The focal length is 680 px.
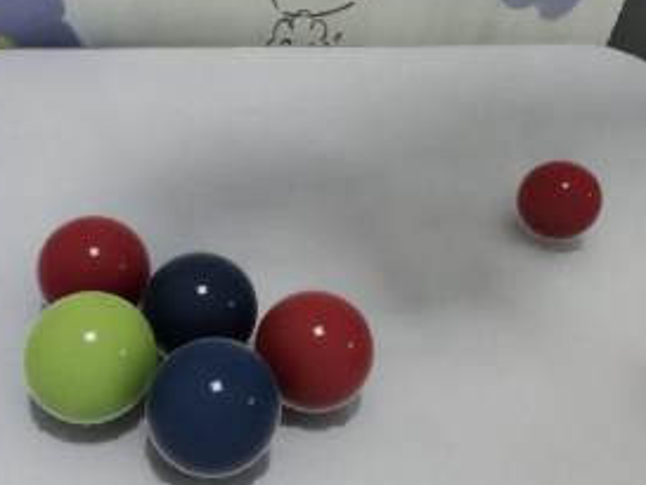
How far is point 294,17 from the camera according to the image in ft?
1.62

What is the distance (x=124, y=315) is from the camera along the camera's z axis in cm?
17.7

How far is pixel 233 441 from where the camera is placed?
0.16m

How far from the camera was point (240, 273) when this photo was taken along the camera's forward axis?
204 millimetres

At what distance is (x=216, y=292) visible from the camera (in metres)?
0.19

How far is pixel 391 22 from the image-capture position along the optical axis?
1.754ft

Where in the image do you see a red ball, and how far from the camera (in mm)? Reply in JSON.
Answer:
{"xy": [566, 197], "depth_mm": 293}

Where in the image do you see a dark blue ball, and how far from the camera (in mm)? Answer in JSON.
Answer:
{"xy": [202, 410], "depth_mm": 161}

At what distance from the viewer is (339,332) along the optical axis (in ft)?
0.62

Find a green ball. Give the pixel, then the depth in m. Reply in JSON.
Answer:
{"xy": [79, 351], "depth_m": 0.167}
